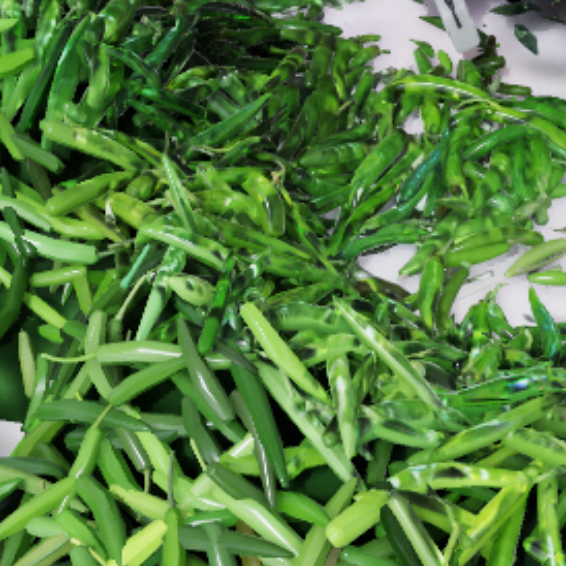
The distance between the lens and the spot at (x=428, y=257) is 41.3 inches.
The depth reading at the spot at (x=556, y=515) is 28.1 inches.
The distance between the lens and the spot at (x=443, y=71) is 48.4 inches.
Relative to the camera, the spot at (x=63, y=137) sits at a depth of 37.0 inches.
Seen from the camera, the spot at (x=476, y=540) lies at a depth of 26.7 inches.
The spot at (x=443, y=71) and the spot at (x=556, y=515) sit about 27.9 inches from each other.
